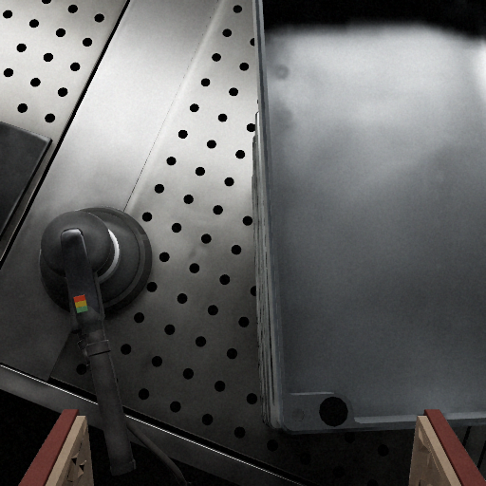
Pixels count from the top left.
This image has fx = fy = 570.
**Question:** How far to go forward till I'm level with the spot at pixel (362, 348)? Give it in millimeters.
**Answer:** The spot at pixel (362, 348): 145 mm.

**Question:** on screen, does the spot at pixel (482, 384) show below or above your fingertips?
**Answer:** In the camera image, the spot at pixel (482, 384) is above the fingertips.

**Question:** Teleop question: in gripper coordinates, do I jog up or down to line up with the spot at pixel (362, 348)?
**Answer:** In the gripper's own frame, the vertical direction toward the spot at pixel (362, 348) is down.

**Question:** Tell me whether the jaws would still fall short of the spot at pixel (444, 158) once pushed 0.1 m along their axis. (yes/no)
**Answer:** yes

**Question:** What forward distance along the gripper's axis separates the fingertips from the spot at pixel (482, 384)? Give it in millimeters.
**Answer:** Roughly 135 mm.

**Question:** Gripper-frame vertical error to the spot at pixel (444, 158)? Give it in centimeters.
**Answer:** Move the gripper 3.3 cm up.

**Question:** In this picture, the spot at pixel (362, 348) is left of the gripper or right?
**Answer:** My answer: right.

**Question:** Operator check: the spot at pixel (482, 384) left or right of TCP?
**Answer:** Right!

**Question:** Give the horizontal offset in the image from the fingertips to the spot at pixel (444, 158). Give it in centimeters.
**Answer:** About 10.9 cm right.

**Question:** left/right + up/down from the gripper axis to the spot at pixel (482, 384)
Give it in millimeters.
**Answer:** Move the gripper 118 mm right and 69 mm down.

